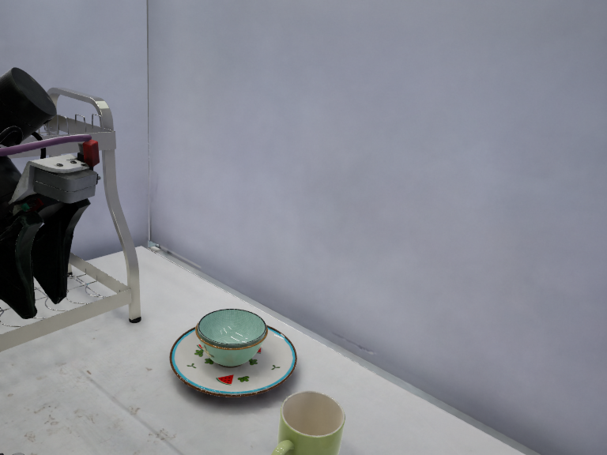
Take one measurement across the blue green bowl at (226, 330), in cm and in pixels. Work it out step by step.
Physical span: about 11.3 cm
Edges: (198, 328), (266, 328)
Apparent span = 266 - 198 = 68 px
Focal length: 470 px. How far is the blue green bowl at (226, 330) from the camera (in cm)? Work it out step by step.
Distance = focal length * physical span / apparent span = 470 * 11.3 / 68 = 78.1 cm
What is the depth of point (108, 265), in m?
1.13
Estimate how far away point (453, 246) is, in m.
0.74
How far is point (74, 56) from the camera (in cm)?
102.1
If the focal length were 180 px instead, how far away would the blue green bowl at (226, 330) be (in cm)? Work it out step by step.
Distance = focal length * physical span / apparent span = 180 * 11.3 / 68 = 29.9 cm
